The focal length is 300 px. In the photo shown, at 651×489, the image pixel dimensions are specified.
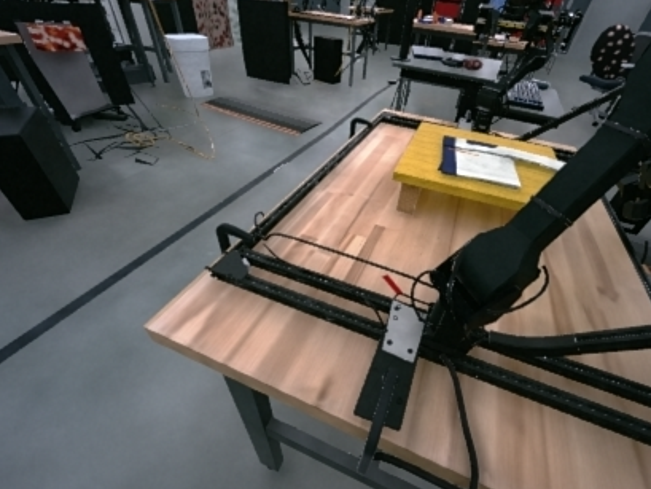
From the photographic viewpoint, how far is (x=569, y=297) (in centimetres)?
50.9

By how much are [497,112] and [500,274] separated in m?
0.91

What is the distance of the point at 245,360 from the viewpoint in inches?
16.61

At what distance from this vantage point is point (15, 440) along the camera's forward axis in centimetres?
113.8

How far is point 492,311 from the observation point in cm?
31.0

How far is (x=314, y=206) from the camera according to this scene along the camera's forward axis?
2.334ft

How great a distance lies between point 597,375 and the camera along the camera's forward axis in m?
0.38

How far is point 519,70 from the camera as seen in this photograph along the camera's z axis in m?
0.96

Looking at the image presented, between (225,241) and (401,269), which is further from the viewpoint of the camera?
(225,241)

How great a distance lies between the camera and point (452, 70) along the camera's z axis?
127.0 centimetres

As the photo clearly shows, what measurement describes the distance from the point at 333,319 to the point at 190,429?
101.8 cm

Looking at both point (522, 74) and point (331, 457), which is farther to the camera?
point (522, 74)

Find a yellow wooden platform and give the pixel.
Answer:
[424, 142]

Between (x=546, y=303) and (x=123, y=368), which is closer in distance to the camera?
(x=546, y=303)

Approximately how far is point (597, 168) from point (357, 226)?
436mm

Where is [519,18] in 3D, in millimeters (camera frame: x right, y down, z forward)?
(514, -594, 747)

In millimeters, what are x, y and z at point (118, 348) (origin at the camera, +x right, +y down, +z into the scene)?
(-890, 453, 1399)

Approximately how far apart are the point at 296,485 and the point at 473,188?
108.8cm
